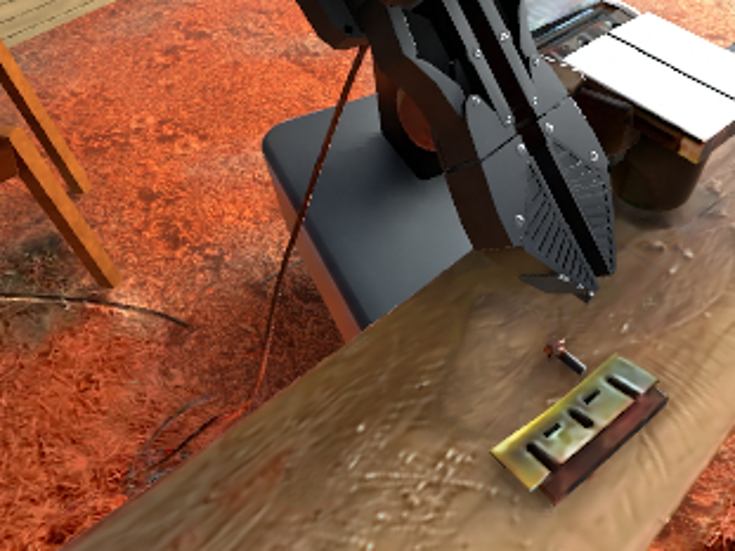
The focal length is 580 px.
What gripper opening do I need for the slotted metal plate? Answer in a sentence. From the image, the width of the slotted metal plate is estimated at 33 millimetres.
